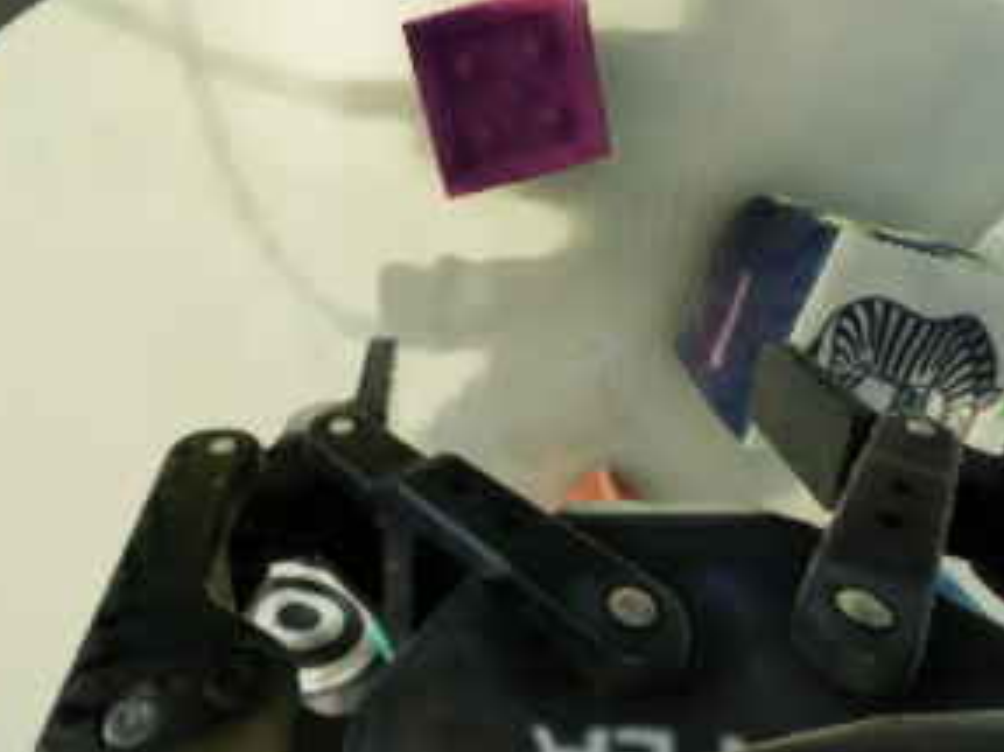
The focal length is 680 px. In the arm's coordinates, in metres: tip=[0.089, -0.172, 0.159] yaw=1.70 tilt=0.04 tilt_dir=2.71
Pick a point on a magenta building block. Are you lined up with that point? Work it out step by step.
Magenta building block: pixel (484, 106)
Where the gripper would land: (514, 246)
Error right in the image ~ -0.019 m
Error up in the image ~ 0.058 m
Image right, in the arm's axes = (cos(yaw), sin(yaw)) = (cos(1.70), sin(1.70)) = (-0.129, 0.992)
Image up, in the arm's axes = (-sin(yaw), cos(yaw)) = (-0.992, -0.129)
Move = error right * image right + error up * image up = -0.019 * (-0.129, 0.992) + 0.058 * (-0.992, -0.129) = (-0.055, -0.026) m
New position = tip + move = (0.089, -0.172) + (-0.055, -0.026) = (0.034, -0.198) m
Distance to move = sqrt((-0.055)**2 + (-0.026)**2) = 0.061 m
Lined up (within 0.02 m)? 0.061 >= 0.02, so no
